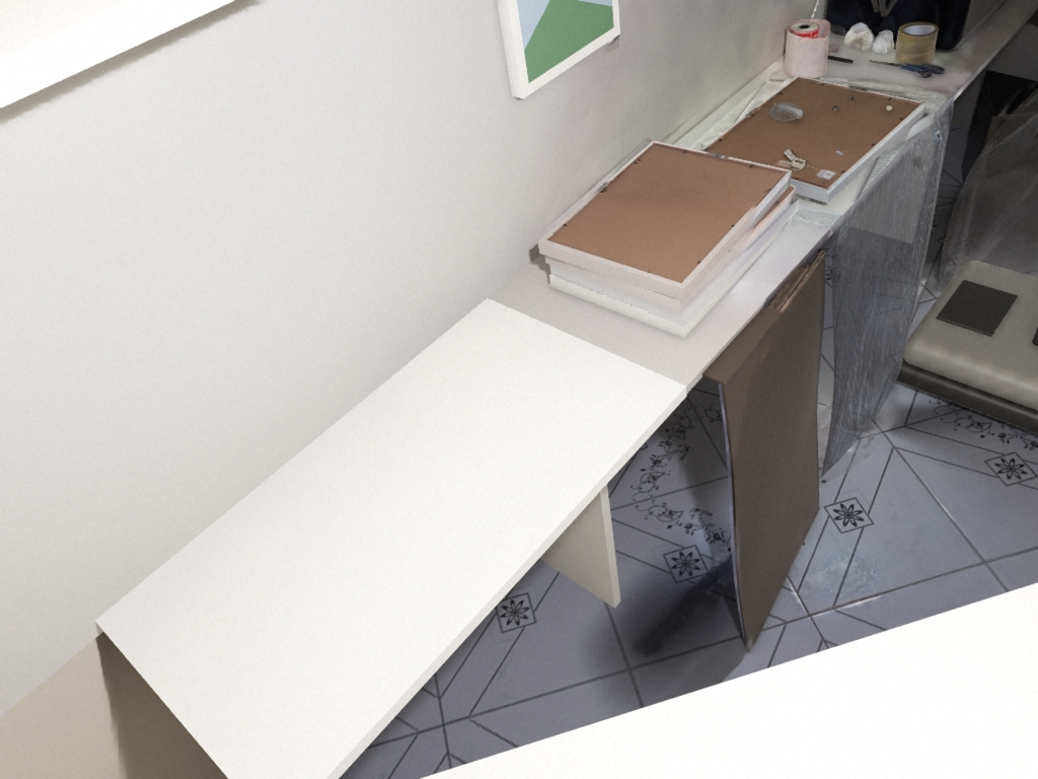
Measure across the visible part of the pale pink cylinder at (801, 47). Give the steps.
Physical size ≈ 10.7 cm
Endpoints: (785, 46), (828, 49)
Apparent size = sqrt((828 - 785)^2 + (49 - 46)^2) = 43 px
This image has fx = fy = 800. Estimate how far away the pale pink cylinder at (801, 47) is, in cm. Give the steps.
Distance = focal length * physical size / apparent size = 800 * 10.7 / 43 = 199.1 cm
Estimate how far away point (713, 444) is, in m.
2.33
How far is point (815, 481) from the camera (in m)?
2.03
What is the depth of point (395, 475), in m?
1.34
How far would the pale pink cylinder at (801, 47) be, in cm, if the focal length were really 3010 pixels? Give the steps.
Distance = focal length * physical size / apparent size = 3010 * 10.7 / 43 = 749.0 cm
